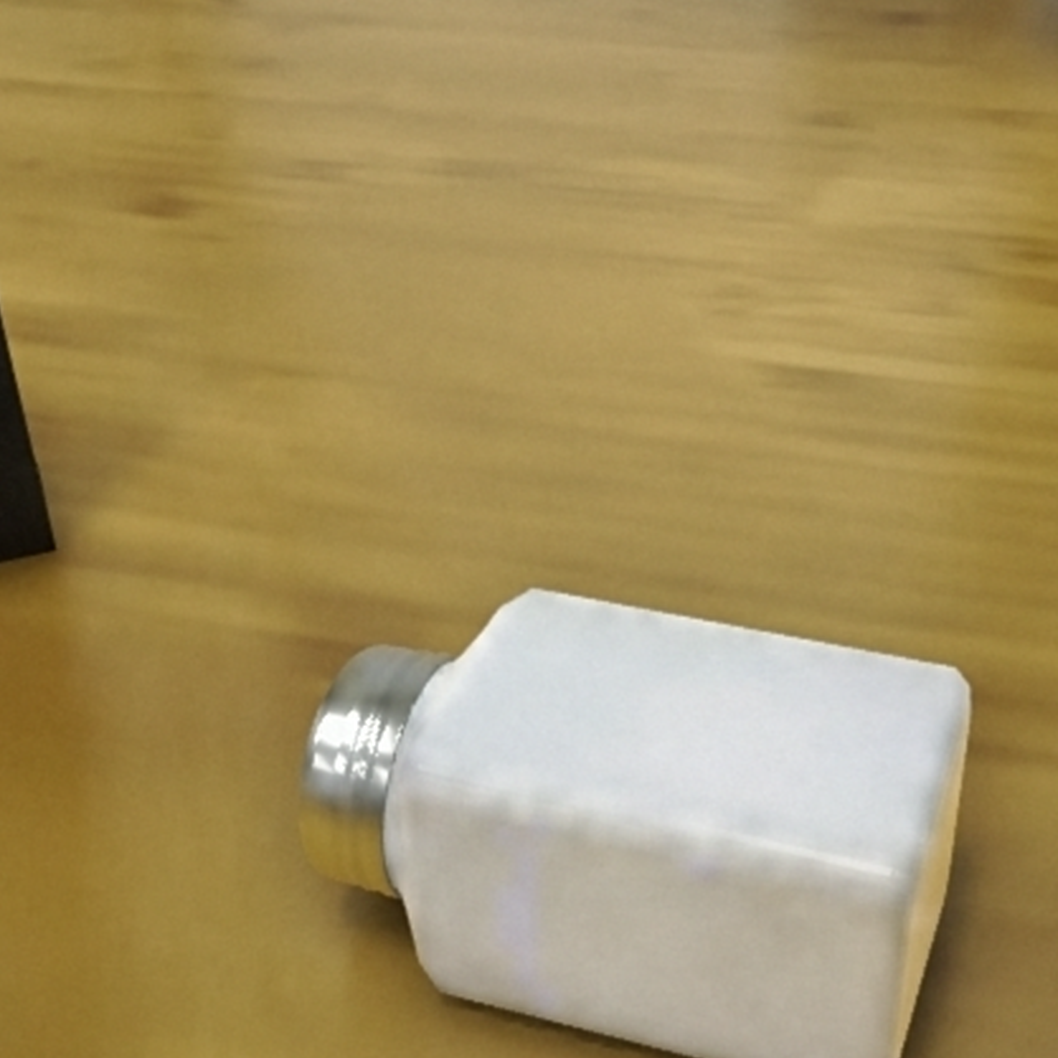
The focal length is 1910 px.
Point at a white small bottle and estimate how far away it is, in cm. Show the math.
Location: (569, 858)
Edges: (396, 756), (943, 893)
Size in pixels = sqrt((943 - 396)^2 + (893 - 756)^2) = 564 px
Actual size ≈ 5.8 cm
Distance = focal length * actual size / size in pixels = 1910 * 5.8 / 564 = 19.6 cm
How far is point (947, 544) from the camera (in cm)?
28.3
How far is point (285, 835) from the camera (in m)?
0.241
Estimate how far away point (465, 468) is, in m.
0.308
